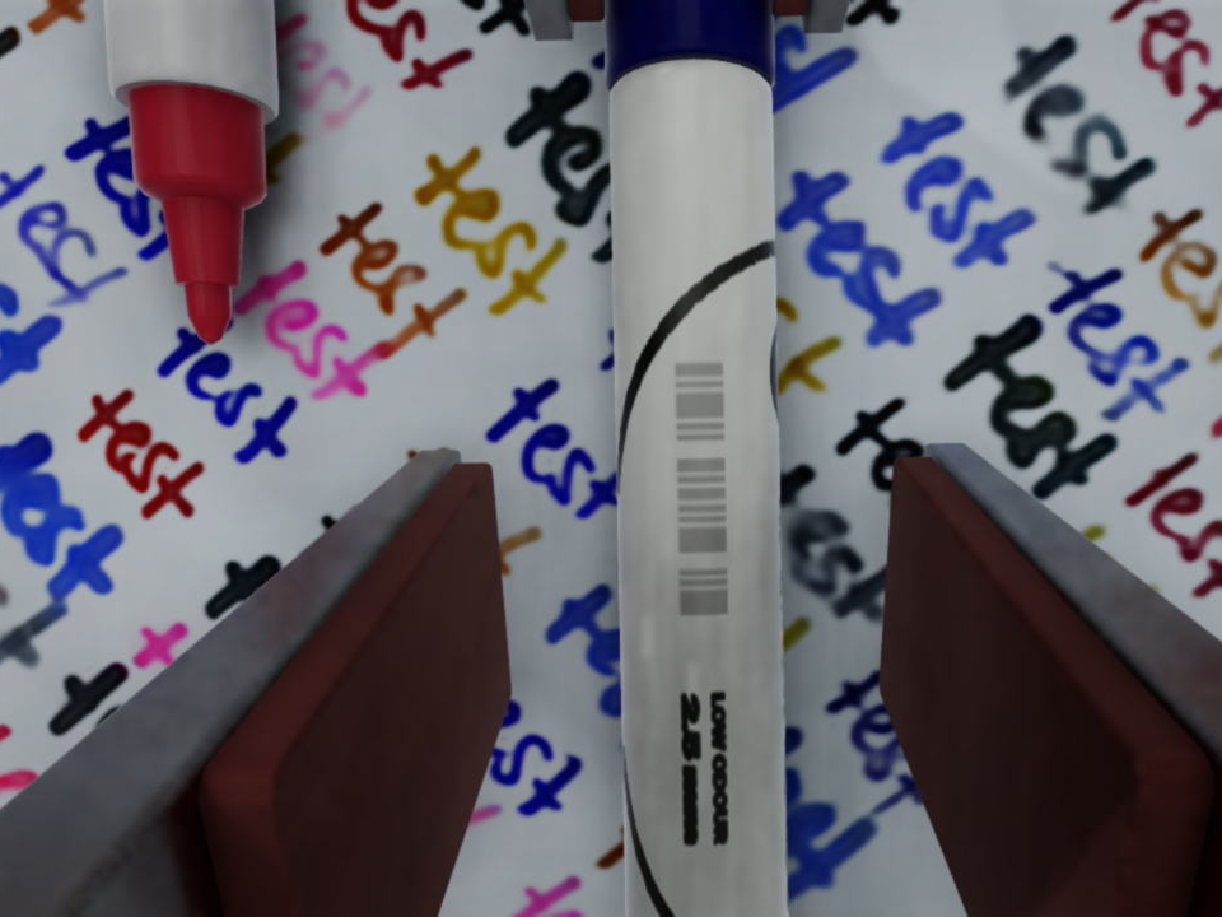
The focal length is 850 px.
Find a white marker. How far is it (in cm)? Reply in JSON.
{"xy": [708, 108], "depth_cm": 7.5}
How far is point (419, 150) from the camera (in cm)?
10.5
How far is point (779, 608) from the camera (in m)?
0.08
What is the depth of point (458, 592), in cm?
6.2
